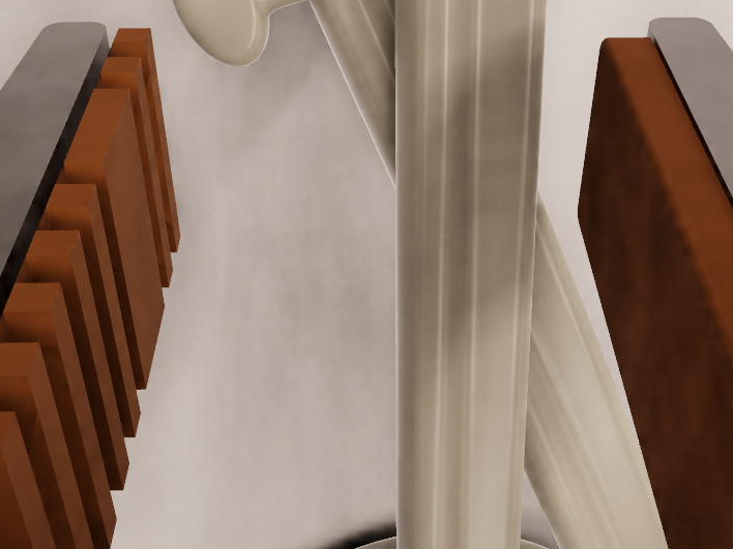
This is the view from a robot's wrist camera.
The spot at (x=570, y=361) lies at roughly 9 centimetres from the camera.
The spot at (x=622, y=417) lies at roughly 9 centimetres from the camera.
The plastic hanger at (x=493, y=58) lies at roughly 7 centimetres from the camera.
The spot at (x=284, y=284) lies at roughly 12 centimetres from the camera.
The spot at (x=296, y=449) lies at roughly 13 centimetres from the camera.
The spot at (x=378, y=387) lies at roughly 13 centimetres from the camera.
